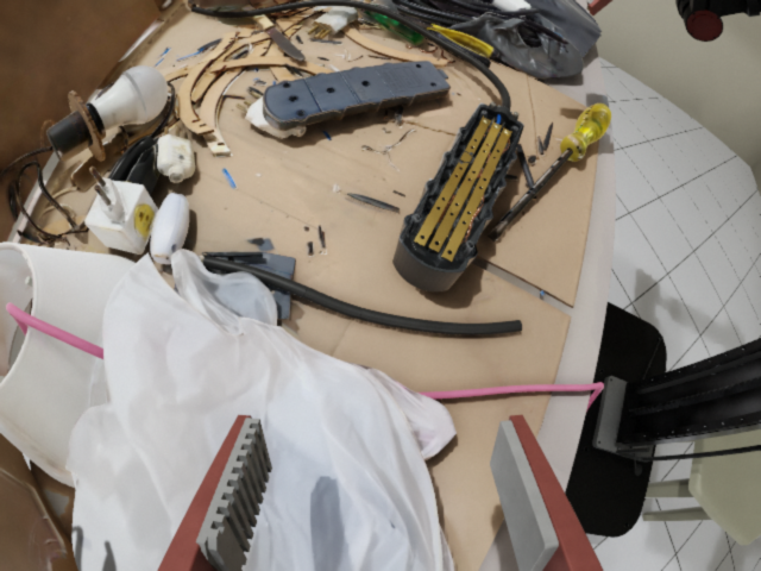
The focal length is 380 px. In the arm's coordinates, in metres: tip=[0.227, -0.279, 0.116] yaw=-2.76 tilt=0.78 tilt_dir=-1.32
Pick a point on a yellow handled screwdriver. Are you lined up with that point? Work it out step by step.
Yellow handled screwdriver: pixel (595, 113)
Spot straight below the gripper: (362, 444)
Gap right in the picture ≈ 0.241 m
Gap up in the picture ≈ 0.297 m
Picture right, in the arm's axes = (cos(yaw), sin(yaw)) = (cos(-2.76), sin(-2.76)) = (-0.928, -0.372)
Picture up, in the arm's axes = (-sin(yaw), cos(yaw)) = (0.372, -0.928)
Move = gap right × picture right + gap up × picture up = 0.241 × (-0.928, -0.372) + 0.297 × (0.372, -0.928) = (-0.113, -0.365) m
Target = tip + move = (0.227, -0.279) + (-0.113, -0.365) = (0.114, -0.644) m
Length of the move = √((-0.113)² + (-0.365)²) = 0.382 m
Lined up (within 0.02 m)? 0.382 ≥ 0.02, so no
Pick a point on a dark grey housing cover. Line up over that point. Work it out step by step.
Dark grey housing cover: pixel (353, 93)
Spot straight below the gripper: (362, 444)
Gap right in the picture ≈ -0.008 m
Gap up in the picture ≈ 0.269 m
Picture right, in the arm's axes = (cos(yaw), sin(yaw)) = (cos(-2.76), sin(-2.76)) = (-0.928, -0.372)
Picture up, in the arm's axes = (-sin(yaw), cos(yaw)) = (0.372, -0.928)
Move = gap right × picture right + gap up × picture up = -0.008 × (-0.928, -0.372) + 0.269 × (0.372, -0.928) = (0.107, -0.247) m
Target = tip + move = (0.227, -0.279) + (0.107, -0.247) = (0.334, -0.526) m
Length of the move = √(0.107² + (-0.247)²) = 0.269 m
Lined up before the move (within 0.02 m)? 0.269 ≥ 0.02, so no
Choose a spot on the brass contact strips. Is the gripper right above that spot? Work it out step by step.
Brass contact strips: pixel (502, 142)
Spot straight below the gripper: (362, 444)
Gap right in the picture ≈ 0.106 m
Gap up in the picture ≈ 0.208 m
Picture right, in the arm's axes = (cos(yaw), sin(yaw)) = (cos(-2.76), sin(-2.76)) = (-0.928, -0.372)
Picture up, in the arm's axes = (-sin(yaw), cos(yaw)) = (0.372, -0.928)
Move = gap right × picture right + gap up × picture up = 0.106 × (-0.928, -0.372) + 0.208 × (0.372, -0.928) = (-0.021, -0.232) m
Target = tip + move = (0.227, -0.279) + (-0.021, -0.232) = (0.206, -0.511) m
Length of the move = √((-0.021)² + (-0.232)²) = 0.233 m
Lined up (within 0.02 m)? 0.233 ≥ 0.02, so no
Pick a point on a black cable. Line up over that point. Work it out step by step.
Black cable: pixel (513, 325)
Spot straight below the gripper: (362, 444)
Gap right in the picture ≈ 0.107 m
Gap up in the picture ≈ 0.073 m
Picture right, in the arm's axes = (cos(yaw), sin(yaw)) = (cos(-2.76), sin(-2.76)) = (-0.928, -0.372)
Picture up, in the arm's axes = (-sin(yaw), cos(yaw)) = (0.372, -0.928)
Move = gap right × picture right + gap up × picture up = 0.107 × (-0.928, -0.372) + 0.073 × (0.372, -0.928) = (-0.072, -0.108) m
Target = tip + move = (0.227, -0.279) + (-0.072, -0.108) = (0.155, -0.387) m
Length of the move = √((-0.072)² + (-0.108)²) = 0.130 m
Lined up before the move (within 0.02 m)? 0.130 ≥ 0.02, so no
